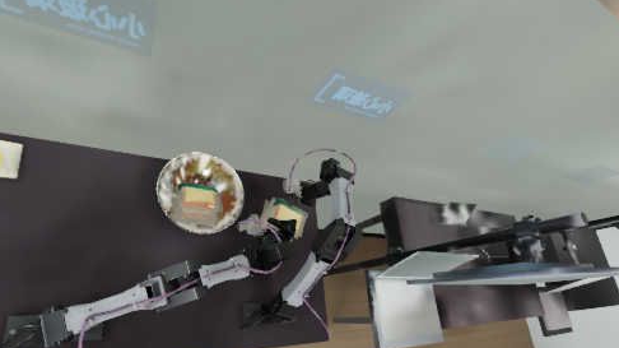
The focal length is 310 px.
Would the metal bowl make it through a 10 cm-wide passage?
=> no
